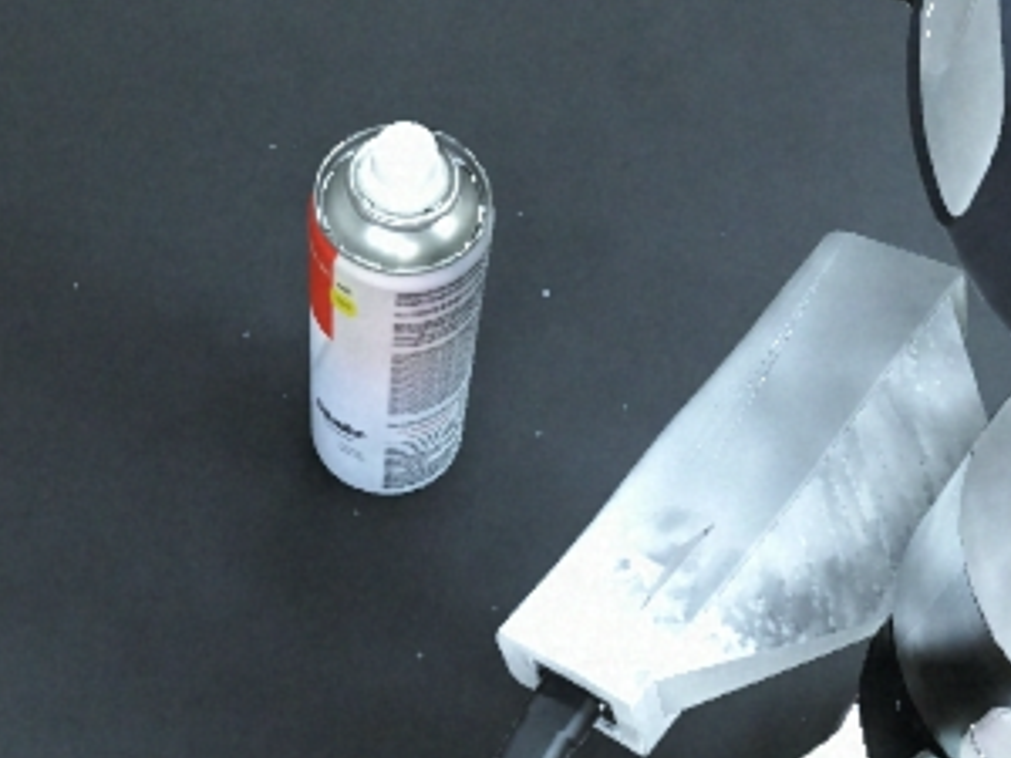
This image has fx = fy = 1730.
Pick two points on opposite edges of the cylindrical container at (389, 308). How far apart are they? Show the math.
True span ≈ 5.1 cm
Opposite edges: (310, 308), (481, 308)
Apparent span = 481 - 310 = 171 px
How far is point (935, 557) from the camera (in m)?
0.33
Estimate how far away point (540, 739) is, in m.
0.35
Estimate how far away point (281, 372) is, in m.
0.62
